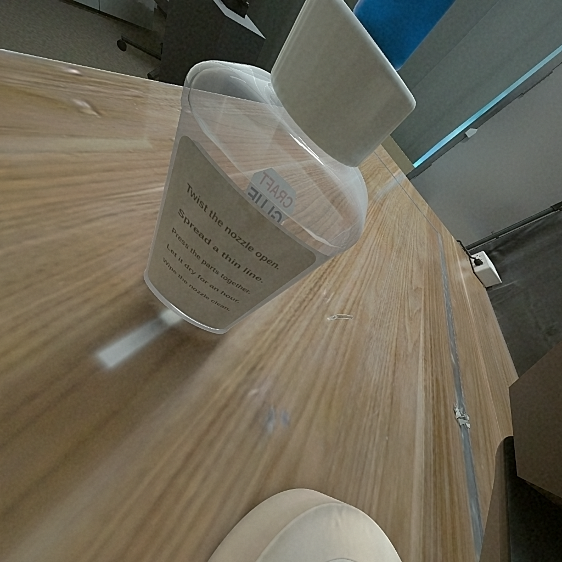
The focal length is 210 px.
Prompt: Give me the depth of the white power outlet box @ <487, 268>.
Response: I'd estimate 69.6 cm.

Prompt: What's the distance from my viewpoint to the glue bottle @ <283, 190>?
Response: Looks like 4.5 cm.

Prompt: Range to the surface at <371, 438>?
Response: Around 15.0 cm.

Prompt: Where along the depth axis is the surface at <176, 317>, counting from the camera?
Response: It's roughly 11.1 cm from the lens.

